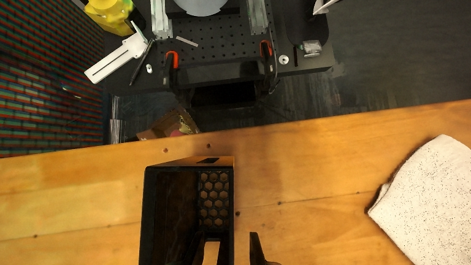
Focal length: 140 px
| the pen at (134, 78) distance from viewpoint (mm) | 332 |
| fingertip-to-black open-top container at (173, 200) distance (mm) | 74 |
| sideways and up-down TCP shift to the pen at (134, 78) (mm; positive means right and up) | (-241, +245) |
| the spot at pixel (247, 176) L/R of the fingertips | right |
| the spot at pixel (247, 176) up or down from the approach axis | up |
